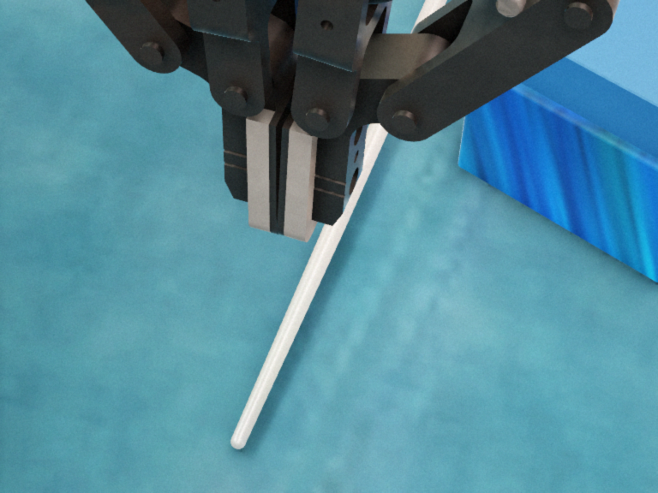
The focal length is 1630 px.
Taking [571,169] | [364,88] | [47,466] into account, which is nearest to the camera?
[364,88]

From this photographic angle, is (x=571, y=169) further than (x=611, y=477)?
Yes

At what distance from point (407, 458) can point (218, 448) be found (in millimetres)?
44

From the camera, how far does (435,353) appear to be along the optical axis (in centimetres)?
40.3

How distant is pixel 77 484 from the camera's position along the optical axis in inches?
14.82

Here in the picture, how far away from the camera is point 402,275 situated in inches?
16.48

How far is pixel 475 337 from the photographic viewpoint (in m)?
0.407

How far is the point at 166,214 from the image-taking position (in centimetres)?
42.9

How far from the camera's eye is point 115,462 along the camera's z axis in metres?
0.380

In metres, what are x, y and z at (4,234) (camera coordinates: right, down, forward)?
(-0.084, -0.003, 0.423)

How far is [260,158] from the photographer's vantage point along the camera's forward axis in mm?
345

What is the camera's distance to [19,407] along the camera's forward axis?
1.276 feet

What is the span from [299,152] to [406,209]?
0.097 m

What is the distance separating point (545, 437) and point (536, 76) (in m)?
0.089

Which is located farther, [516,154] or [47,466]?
[516,154]

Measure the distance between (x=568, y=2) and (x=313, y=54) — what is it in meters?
0.051

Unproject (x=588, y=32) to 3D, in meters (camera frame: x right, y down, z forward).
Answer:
(0.046, -0.038, 0.289)
